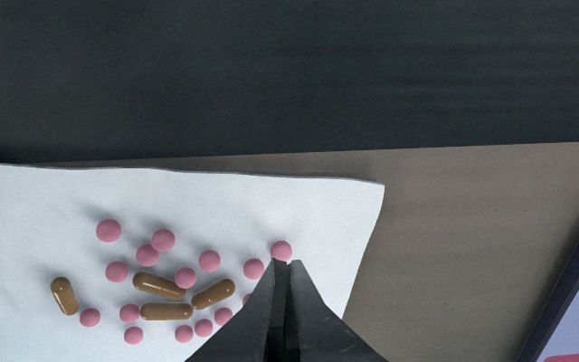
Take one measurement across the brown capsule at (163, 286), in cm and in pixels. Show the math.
Physical span: about 2.1 cm
Edge pixels: (133, 277), (185, 294)
Span in pixels = sqrt((185 - 133)^2 + (294 - 277)^2) = 55 px
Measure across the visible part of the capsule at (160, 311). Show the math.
Physical span: about 2.1 cm
Edge pixels: (139, 311), (193, 311)
Span in pixels = 193 - 139 = 54 px
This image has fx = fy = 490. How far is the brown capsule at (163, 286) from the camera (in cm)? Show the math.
Distance from the camera = focal length * physical span / span in pixels = 490 * 2.1 / 55 = 18.7 cm
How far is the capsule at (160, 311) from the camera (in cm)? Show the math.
Distance from the camera = focal length * physical span / span in pixels = 490 * 2.1 / 54 = 19.1 cm
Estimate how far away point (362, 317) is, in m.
0.221
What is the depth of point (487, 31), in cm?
12.5
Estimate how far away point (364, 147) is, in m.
0.150
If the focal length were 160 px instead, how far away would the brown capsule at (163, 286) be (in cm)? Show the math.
Distance from the camera = focal length * physical span / span in pixels = 160 * 2.1 / 55 = 6.1 cm
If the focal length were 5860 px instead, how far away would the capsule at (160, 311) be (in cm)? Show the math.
Distance from the camera = focal length * physical span / span in pixels = 5860 * 2.1 / 54 = 227.9 cm
